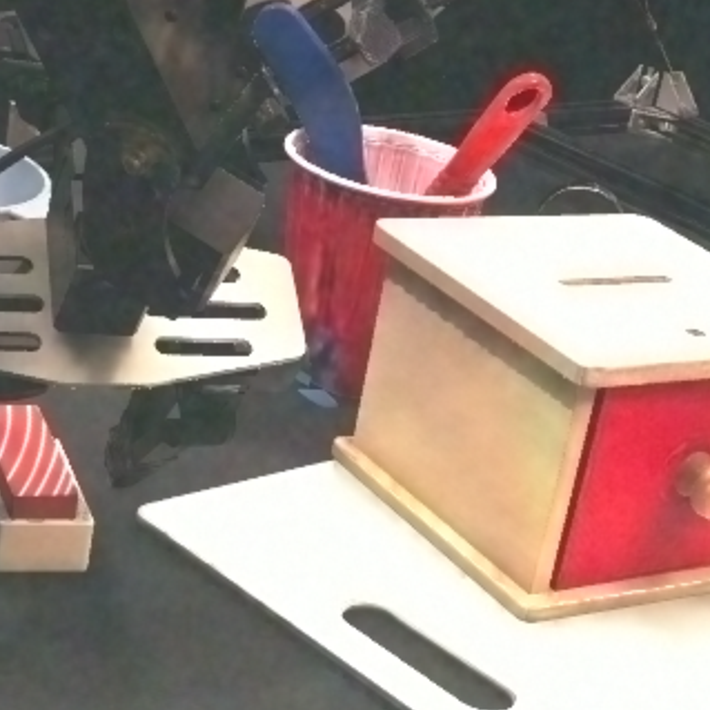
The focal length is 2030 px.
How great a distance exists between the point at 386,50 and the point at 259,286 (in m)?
0.26

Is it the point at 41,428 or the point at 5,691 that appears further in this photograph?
the point at 41,428

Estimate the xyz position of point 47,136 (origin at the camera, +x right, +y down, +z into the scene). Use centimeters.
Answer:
(-10.2, -7.2, 68.2)

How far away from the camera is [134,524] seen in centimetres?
80.7

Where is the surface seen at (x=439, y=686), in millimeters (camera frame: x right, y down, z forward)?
(31, 120, 734)

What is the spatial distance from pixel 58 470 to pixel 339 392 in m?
0.22

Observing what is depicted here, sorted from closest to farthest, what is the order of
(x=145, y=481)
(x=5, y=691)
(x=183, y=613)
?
(x=5, y=691) → (x=183, y=613) → (x=145, y=481)

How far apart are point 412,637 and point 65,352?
0.587ft

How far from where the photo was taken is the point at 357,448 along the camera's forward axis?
2.882 ft

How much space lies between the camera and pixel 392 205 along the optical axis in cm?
90.7

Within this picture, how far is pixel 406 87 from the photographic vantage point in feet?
4.53

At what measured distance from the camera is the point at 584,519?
0.78 meters

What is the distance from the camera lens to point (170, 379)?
0.69 m

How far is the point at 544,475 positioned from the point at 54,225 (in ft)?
0.69

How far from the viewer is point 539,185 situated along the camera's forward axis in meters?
1.35

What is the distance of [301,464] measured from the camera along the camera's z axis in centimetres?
88.6
